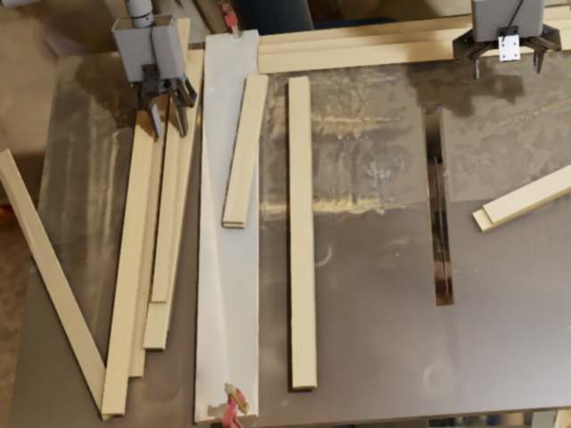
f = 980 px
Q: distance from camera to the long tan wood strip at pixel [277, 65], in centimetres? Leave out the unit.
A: 172
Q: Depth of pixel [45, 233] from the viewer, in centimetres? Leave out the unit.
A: 167
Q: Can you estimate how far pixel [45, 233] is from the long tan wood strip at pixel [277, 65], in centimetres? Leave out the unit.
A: 49
